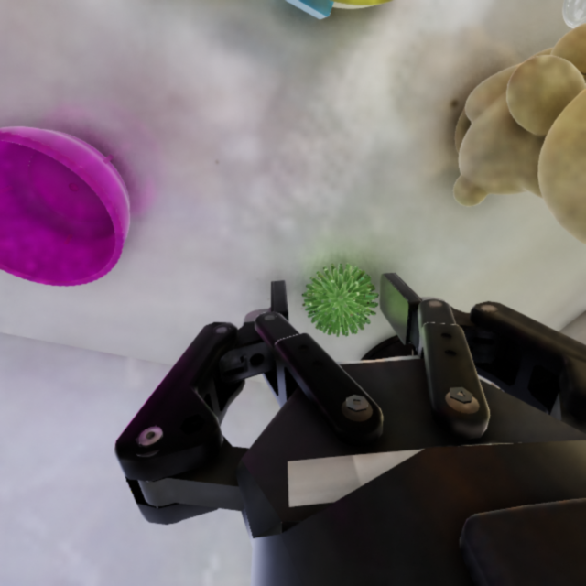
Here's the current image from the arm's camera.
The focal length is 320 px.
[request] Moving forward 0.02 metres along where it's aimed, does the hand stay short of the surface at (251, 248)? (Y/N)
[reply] N
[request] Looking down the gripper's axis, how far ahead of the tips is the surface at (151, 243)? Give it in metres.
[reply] 0.006 metres
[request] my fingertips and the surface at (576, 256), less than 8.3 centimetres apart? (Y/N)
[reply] N
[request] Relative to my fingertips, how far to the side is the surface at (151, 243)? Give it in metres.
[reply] Left 0.093 metres
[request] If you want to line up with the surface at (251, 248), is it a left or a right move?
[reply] Left
